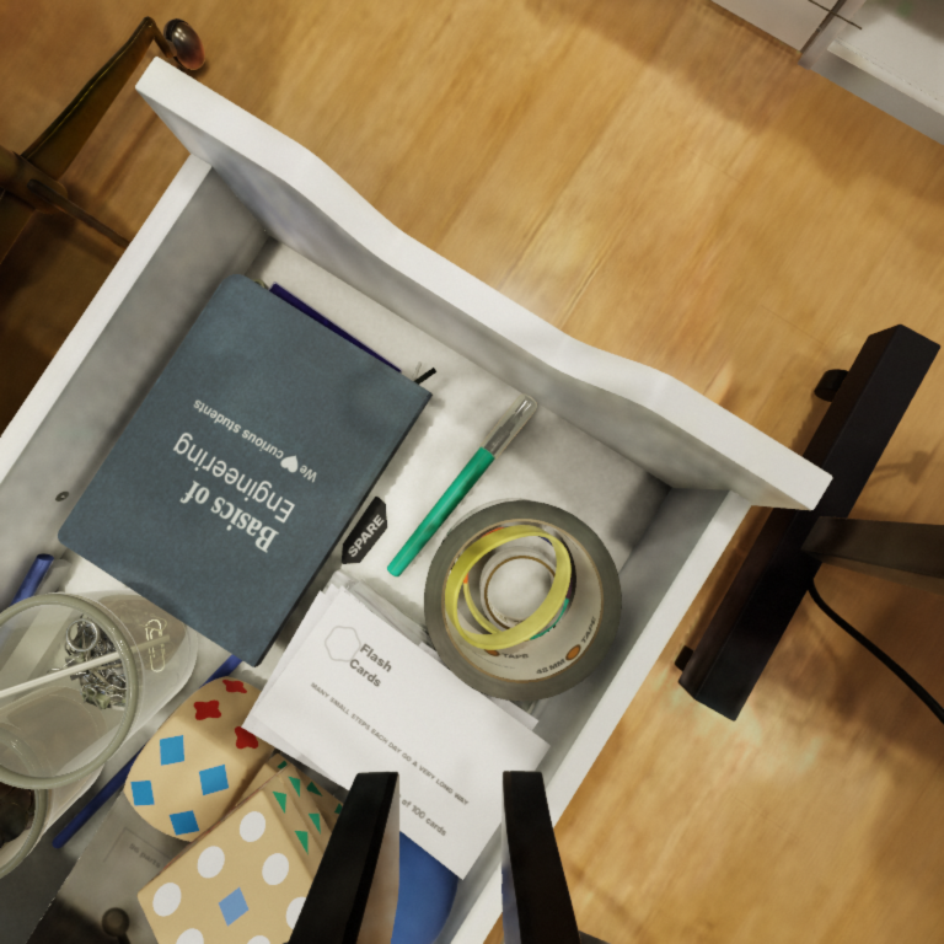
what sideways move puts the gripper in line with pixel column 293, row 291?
Something like 10.7 cm left.
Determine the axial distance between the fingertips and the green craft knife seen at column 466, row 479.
About 17.4 cm, forward only.
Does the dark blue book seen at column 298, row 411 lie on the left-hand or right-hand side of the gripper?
It's left for the dark blue book seen at column 298, row 411.
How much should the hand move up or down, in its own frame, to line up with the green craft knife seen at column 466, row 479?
The up/down offset of the green craft knife seen at column 466, row 479 from the tool axis, in the gripper frame, is 5.8 cm up.
